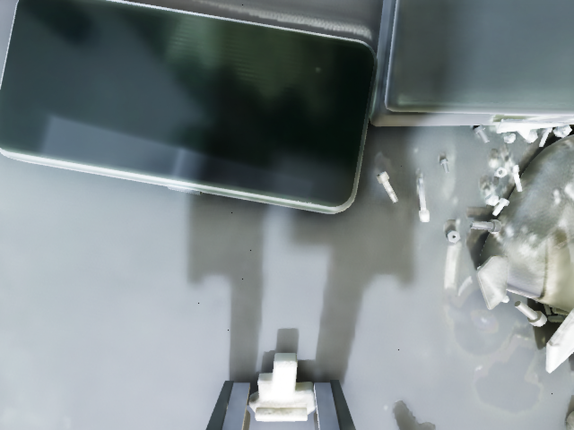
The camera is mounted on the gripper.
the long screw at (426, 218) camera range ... 135 millimetres
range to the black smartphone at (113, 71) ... 127 millimetres
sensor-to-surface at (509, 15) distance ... 117 millimetres
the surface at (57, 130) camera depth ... 126 millimetres
